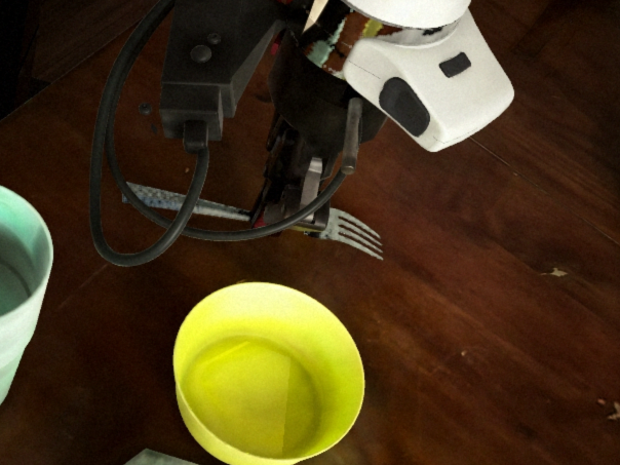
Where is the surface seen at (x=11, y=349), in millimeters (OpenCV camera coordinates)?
(-152, 60, 521)

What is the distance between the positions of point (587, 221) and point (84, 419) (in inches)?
17.67

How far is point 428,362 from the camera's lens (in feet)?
2.346

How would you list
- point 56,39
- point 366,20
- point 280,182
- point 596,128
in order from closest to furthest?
point 366,20 < point 280,182 < point 596,128 < point 56,39

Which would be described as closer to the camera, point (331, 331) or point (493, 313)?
point (331, 331)

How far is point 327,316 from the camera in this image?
2.147ft

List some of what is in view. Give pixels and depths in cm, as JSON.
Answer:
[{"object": "yellow bowl", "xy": [270, 408], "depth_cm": 65.3}, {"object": "silver fork", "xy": [332, 234], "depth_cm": 69.1}]

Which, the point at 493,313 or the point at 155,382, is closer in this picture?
the point at 155,382

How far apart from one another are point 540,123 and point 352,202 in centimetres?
22.0

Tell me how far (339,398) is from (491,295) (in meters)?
0.178

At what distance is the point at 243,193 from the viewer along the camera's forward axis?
2.458 feet

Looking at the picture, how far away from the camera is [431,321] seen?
0.736m

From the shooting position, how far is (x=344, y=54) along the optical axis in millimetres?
518

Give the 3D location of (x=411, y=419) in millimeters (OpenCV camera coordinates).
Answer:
(68, 126, 685)

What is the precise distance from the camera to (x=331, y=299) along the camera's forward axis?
28.34 inches

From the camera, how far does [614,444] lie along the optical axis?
0.724m

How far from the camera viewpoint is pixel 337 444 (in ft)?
2.155

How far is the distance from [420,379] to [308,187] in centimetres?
18.6
